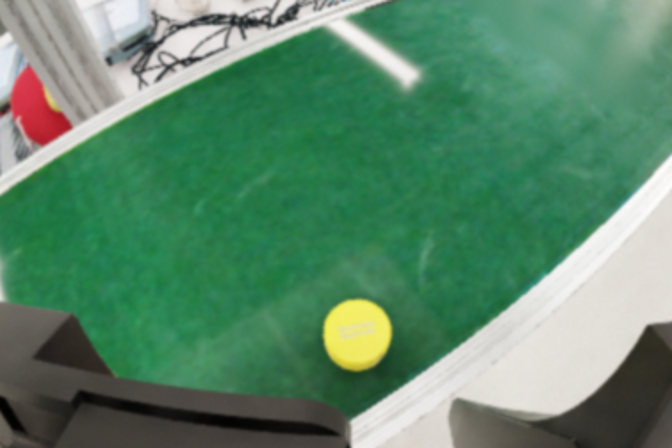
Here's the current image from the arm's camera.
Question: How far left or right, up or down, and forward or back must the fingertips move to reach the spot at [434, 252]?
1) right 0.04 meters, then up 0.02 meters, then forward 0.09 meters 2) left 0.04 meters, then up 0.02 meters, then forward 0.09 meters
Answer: 1)

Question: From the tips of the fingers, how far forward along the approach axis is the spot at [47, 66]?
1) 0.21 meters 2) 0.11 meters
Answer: 1)

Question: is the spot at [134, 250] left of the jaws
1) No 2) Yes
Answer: 2)

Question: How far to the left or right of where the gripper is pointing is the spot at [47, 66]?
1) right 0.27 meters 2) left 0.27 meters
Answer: 2)

